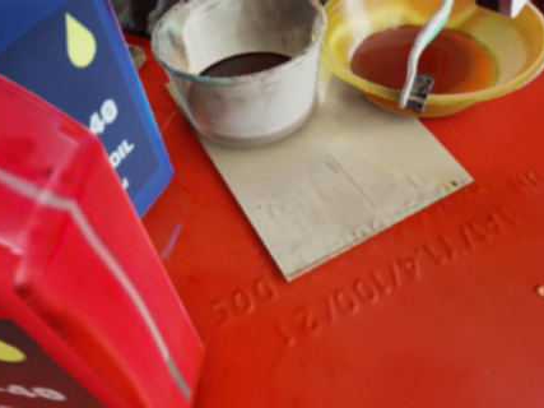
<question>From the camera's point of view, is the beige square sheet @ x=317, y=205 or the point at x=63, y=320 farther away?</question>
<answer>The beige square sheet @ x=317, y=205</answer>
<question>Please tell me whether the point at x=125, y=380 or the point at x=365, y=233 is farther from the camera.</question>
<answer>The point at x=365, y=233</answer>
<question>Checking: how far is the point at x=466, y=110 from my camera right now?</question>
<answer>About 34.9 cm</answer>
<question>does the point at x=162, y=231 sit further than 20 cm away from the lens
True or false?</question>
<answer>True</answer>
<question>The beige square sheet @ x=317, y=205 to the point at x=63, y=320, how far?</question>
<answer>About 19.7 cm</answer>
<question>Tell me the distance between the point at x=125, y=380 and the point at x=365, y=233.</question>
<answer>About 16.5 cm</answer>
